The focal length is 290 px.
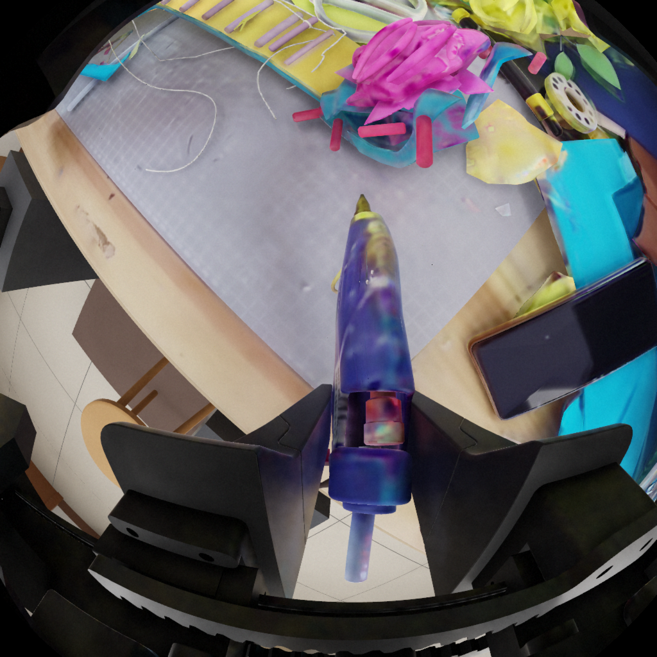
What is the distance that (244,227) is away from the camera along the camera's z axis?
0.576 ft

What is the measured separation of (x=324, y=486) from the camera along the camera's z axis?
167 mm

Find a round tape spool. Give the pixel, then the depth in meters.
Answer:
(581, 122), 0.116 meters

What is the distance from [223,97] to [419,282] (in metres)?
0.194

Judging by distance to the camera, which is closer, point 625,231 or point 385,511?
point 385,511

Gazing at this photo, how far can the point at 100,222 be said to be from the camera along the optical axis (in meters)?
0.180

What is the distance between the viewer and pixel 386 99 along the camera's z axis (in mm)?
103

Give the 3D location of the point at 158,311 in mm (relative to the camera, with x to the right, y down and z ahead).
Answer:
(-127, -13, 192)

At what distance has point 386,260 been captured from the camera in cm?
9.3

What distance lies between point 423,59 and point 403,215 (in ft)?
0.326

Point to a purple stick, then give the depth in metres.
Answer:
(293, 33), 0.117 metres

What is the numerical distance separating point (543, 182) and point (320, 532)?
4.865ft

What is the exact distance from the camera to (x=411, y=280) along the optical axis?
0.177 m

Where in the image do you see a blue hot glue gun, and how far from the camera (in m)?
[376,472], 0.065 m

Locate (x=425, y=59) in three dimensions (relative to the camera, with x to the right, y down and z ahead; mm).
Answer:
(39, -109, 78)

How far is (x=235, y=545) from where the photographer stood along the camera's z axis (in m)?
0.032

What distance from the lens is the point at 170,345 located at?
0.197 metres

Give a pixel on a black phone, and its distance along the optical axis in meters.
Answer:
(511, 352), 0.169 meters

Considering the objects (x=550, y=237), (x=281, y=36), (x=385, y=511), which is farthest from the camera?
(x=550, y=237)

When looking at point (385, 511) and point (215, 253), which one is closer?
point (385, 511)

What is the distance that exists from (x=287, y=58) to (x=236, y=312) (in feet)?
0.583
